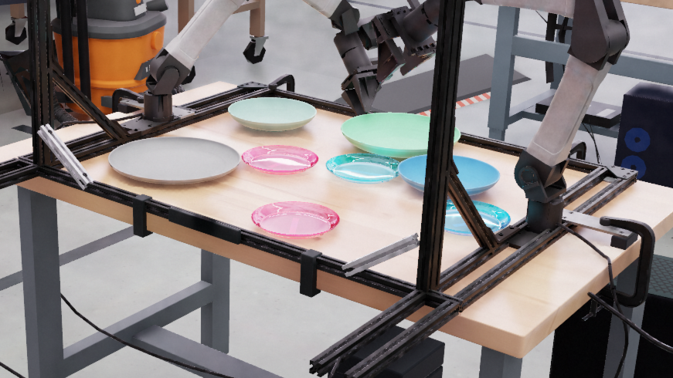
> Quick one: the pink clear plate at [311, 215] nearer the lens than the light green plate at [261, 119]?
Yep.
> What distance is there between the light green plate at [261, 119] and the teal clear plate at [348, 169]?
Approx. 1.2 feet.
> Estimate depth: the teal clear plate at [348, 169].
Approx. 7.6 feet.
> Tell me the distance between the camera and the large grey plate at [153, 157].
Approx. 7.6 feet.
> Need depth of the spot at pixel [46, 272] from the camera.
Approx. 8.0 feet.
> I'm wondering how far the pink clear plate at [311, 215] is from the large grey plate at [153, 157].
Approx. 1.4 feet.
